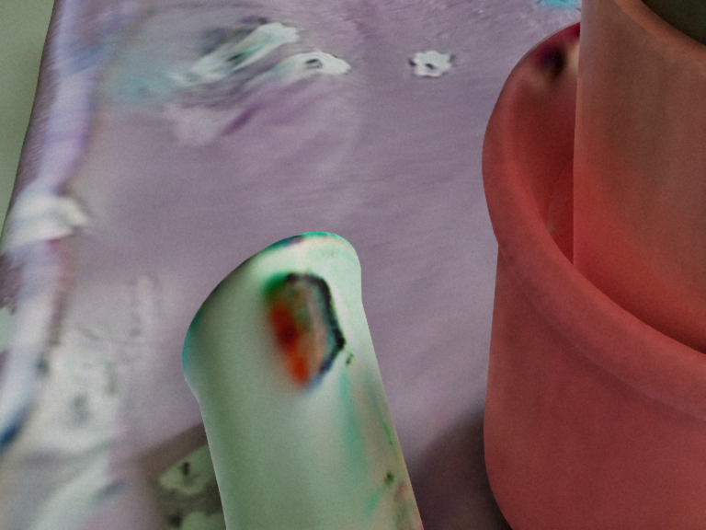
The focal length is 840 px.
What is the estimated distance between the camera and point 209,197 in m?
0.30

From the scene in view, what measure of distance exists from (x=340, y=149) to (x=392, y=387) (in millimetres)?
114

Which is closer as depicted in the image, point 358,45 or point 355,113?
point 355,113

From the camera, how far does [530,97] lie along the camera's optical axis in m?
0.15

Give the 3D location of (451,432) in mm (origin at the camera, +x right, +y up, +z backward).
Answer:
(27, -46, -231)

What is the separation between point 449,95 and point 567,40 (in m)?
0.20

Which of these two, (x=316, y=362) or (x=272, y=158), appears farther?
(x=272, y=158)

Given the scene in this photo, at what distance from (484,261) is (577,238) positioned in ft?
0.40

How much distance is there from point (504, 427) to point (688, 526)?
4.1 centimetres

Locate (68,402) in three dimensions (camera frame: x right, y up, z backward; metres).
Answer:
(-0.078, -0.037, -0.230)

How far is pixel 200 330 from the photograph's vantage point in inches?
8.00

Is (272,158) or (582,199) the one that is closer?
(582,199)

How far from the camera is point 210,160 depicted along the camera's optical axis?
31.3 cm

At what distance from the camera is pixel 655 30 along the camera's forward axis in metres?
0.11

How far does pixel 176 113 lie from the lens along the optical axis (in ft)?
1.08

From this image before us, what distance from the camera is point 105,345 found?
9.70 inches

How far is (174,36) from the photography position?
0.37 m
